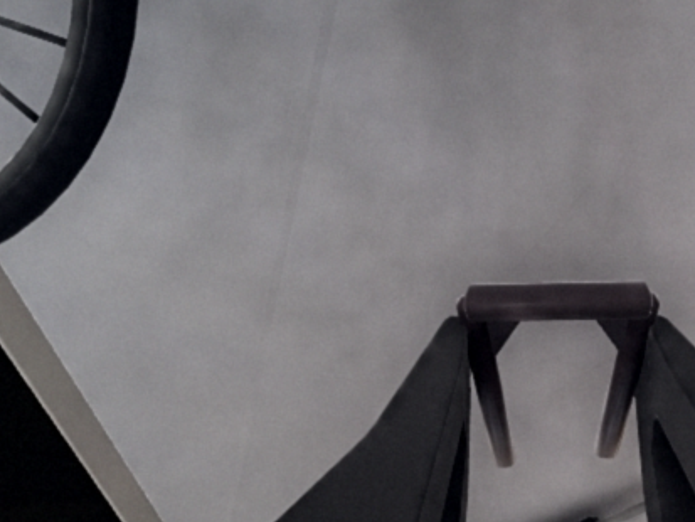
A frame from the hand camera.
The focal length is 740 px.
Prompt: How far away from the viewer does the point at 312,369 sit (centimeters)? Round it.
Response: 15 cm

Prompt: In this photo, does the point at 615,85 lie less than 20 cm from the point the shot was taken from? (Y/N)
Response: Y

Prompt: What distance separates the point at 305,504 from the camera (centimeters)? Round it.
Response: 6 cm

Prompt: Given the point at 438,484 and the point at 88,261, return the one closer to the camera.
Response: the point at 438,484

